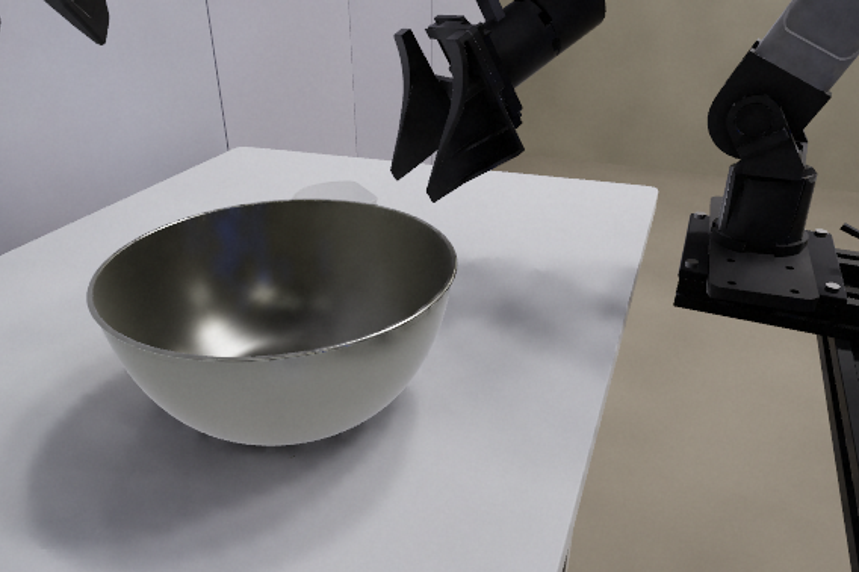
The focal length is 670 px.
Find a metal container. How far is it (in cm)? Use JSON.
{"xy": [339, 320], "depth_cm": 50.0}
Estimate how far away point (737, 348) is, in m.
1.814
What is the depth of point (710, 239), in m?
0.554
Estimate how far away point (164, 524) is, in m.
0.348
